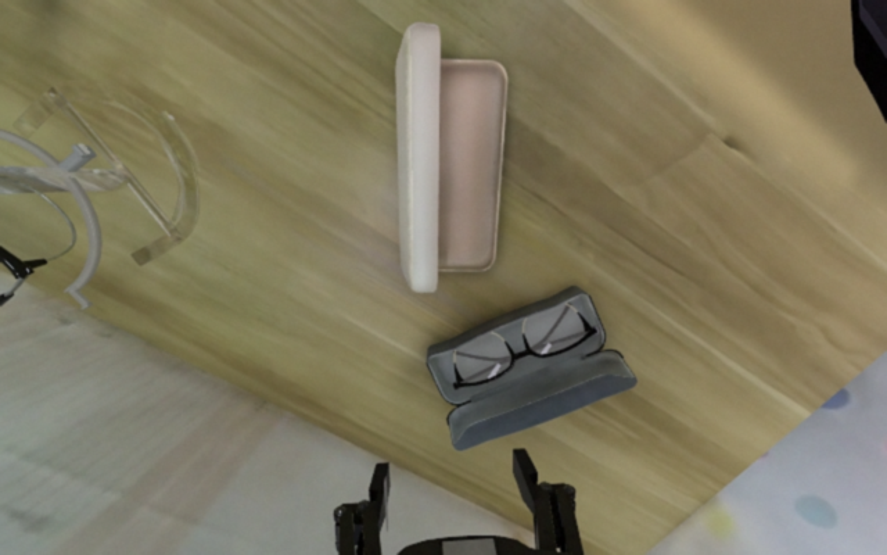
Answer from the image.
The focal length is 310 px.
What forward distance along the gripper's pointing direction separates the fingertips from the clear display rack at pixel (47, 104)?
approximately 0.11m
What forward distance along the gripper's pointing direction separates the fingertips from the cream glasses case at pixel (435, 131)?
approximately 0.03m
What forward distance along the gripper's pointing direction separates the fingertips from the surface at (729, 275)?
approximately 0.12m
What forward distance along the gripper's pointing direction separates the fingertips from the surface at (11, 329)?
approximately 0.12m
What forward distance along the gripper's pointing direction separates the fingertips from the surface at (46, 33)?
approximately 0.11m
How far is the surface at (46, 33) laterally from where the fingertips are?
0.30m to the left
Is the clear display rack at pixel (47, 104) right of the gripper or left of it?
left
